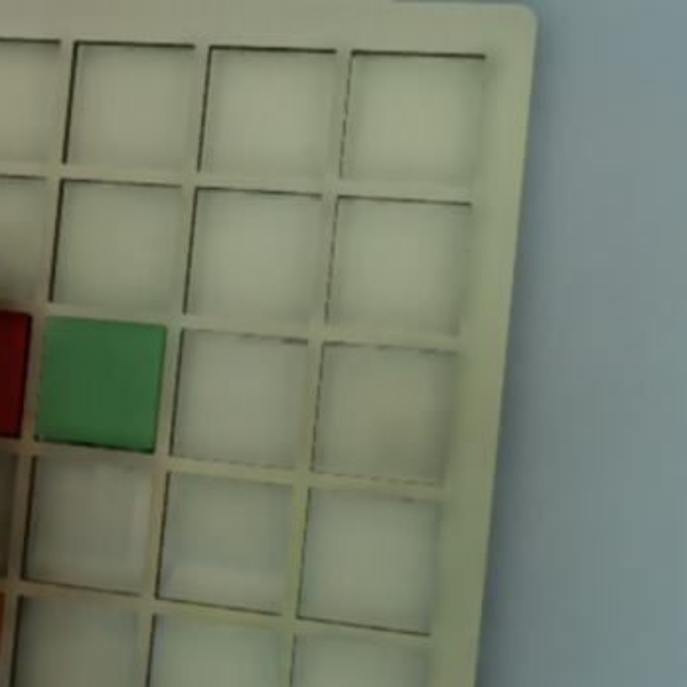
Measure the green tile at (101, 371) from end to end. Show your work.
Actual size ≈ 2.5 cm
Opposite edges: (94, 443), (107, 319)
Apparent size = √((107 - 94)² + (443 - 319)²) = 125 px
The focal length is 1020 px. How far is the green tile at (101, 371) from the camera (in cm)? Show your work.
Depth = focal length · actual size / apparent size = 1020 · 2.5 / 125 = 20.4 cm
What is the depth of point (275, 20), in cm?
20.5
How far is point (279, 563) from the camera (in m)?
0.205
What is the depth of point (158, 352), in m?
0.206
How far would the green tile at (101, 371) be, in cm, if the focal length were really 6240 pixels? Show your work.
Depth = focal length · actual size / apparent size = 6240 · 2.5 / 125 = 124.8 cm
